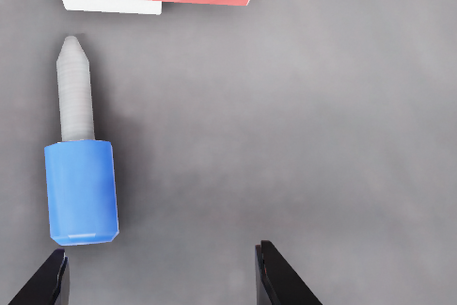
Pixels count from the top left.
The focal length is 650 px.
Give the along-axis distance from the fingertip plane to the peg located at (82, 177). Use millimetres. About 21 millimetres
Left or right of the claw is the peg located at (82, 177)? Left
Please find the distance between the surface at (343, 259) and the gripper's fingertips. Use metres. About 0.059 metres
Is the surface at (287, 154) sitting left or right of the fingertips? Right
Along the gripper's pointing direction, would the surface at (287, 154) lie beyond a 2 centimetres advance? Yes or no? Yes
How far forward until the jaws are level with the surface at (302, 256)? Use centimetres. About 2.6 centimetres
